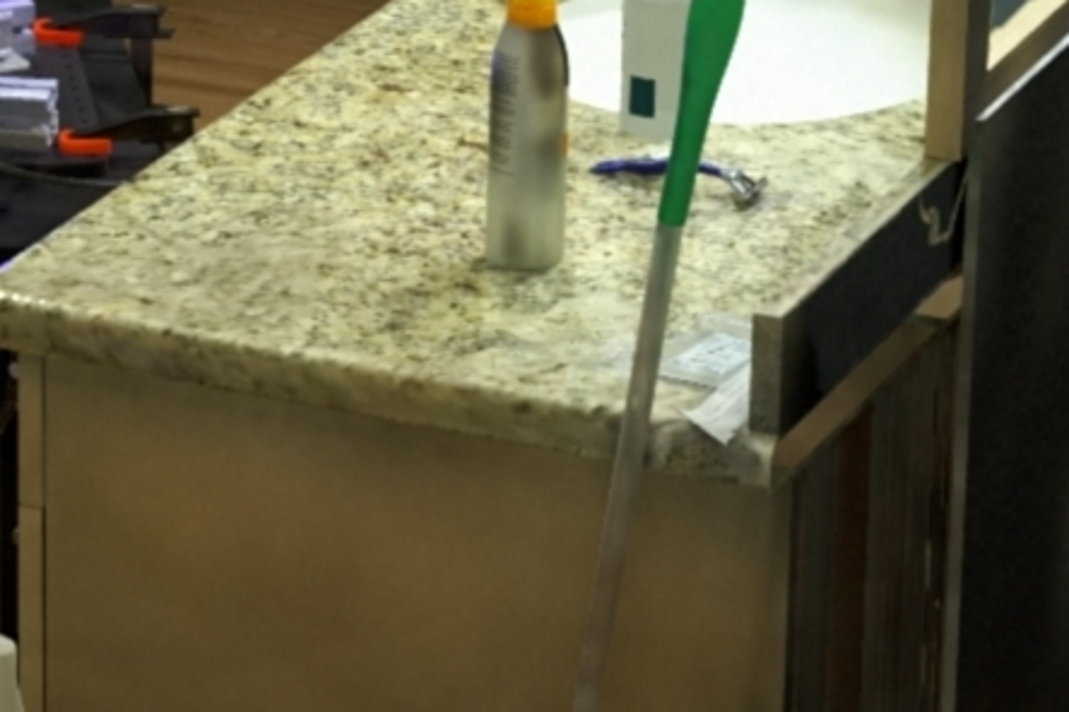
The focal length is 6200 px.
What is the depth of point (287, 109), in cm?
438.4
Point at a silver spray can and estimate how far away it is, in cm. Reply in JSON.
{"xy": [521, 78], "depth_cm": 403.9}
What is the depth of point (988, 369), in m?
4.170
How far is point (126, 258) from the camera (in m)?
4.099
